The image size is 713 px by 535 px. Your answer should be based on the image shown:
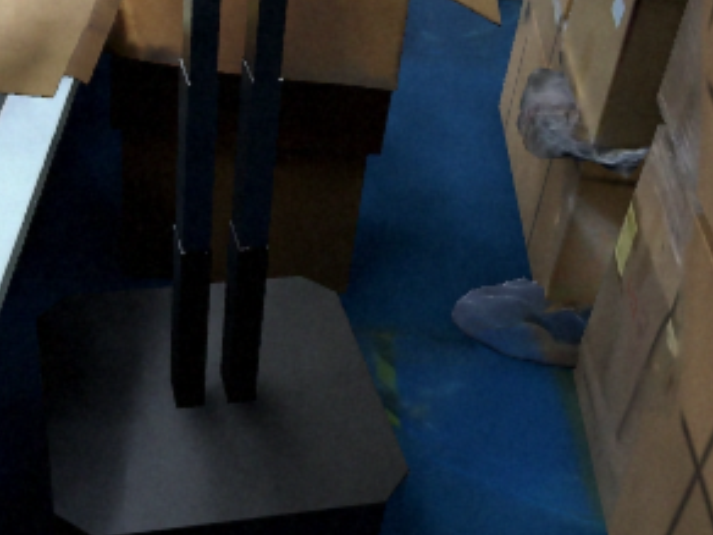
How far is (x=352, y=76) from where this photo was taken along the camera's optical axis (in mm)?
2186

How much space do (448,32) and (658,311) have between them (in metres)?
2.025

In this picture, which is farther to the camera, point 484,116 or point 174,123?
point 484,116

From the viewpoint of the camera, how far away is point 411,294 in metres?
2.722

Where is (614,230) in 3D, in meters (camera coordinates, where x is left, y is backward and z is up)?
(-0.569, -2.533, 0.081)

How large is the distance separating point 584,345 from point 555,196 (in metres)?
0.372

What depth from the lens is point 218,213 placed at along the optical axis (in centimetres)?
253.4

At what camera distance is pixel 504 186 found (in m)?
3.147

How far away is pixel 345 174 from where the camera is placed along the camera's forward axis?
2.477 meters

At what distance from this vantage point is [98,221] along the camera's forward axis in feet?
9.189

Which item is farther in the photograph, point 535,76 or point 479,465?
point 535,76

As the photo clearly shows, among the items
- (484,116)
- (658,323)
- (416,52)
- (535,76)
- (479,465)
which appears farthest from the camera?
(416,52)

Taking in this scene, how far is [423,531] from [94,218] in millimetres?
1204

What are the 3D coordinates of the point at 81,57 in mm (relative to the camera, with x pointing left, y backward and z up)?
(462, -1853, 354)

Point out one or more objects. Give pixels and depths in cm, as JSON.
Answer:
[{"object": "brown cardboard sheet", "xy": [13, 15], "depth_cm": 193.9}, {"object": "crumpled plastic wrap", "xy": [562, 135], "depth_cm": 234.9}]

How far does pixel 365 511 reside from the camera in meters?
1.877

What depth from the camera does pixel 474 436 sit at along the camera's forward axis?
7.791 ft

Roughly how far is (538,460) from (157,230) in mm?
987
